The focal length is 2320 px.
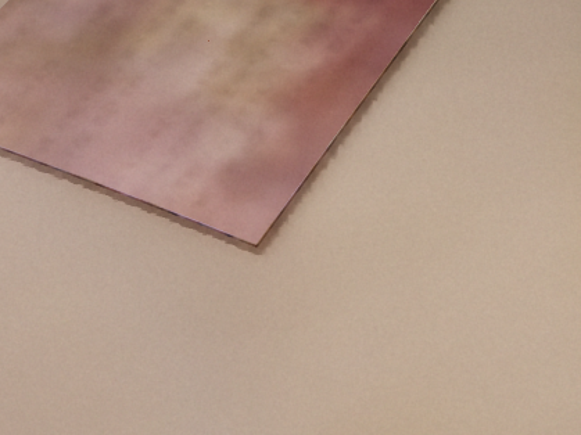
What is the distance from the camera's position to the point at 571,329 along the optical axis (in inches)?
13.66

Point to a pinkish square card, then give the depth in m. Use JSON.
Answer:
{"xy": [118, 85], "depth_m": 0.398}

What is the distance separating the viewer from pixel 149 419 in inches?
13.81

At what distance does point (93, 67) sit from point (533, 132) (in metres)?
0.08

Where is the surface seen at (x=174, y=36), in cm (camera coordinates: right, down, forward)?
(-2.0, -3.1, 40.4)

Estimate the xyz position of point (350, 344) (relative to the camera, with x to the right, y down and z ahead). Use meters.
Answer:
(0.009, 0.019, 0.353)

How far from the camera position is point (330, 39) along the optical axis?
15.59 inches

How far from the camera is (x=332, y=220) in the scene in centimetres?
37.1

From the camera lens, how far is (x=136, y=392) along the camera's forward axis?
355 millimetres

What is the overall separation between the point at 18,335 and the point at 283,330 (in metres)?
0.04

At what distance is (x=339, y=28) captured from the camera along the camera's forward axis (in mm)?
397

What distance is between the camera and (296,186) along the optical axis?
0.38 m

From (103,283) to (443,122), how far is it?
61 mm

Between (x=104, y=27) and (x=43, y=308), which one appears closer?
(x=43, y=308)

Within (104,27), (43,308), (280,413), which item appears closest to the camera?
(280,413)

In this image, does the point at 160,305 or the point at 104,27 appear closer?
the point at 160,305

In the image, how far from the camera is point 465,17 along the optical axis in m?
0.40

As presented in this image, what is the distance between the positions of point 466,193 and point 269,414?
0.166ft
